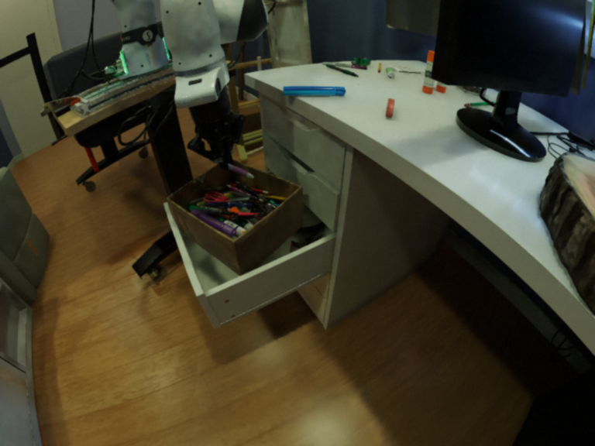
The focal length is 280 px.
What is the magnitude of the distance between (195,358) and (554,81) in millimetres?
1228

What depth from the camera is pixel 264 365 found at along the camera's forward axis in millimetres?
818

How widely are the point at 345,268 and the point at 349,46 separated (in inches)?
46.39

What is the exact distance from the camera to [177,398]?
2.339 feet

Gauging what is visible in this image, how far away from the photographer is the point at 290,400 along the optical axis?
73.0cm

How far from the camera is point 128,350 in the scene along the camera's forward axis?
32.16 inches

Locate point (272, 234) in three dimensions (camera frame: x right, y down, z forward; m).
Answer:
(-0.051, 0.023, 0.559)

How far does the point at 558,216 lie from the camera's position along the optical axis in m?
0.201

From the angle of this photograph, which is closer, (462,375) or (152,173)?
(462,375)

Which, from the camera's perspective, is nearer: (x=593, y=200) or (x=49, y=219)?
(x=593, y=200)

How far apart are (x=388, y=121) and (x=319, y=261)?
34.9 cm

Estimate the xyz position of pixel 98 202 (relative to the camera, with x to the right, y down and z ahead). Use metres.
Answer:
(-1.281, -0.132, 1.457)

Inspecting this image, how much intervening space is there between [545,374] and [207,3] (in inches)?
58.23

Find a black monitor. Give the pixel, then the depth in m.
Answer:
[483, 43], 0.206 m

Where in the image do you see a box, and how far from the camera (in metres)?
[242,260], 0.512 metres

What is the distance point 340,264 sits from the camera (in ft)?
2.126

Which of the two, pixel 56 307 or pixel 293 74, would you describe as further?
pixel 56 307

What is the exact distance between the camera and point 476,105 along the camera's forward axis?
514mm

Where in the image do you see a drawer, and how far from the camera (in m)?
(327, 150), 0.500 m

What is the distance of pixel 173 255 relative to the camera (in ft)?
3.795
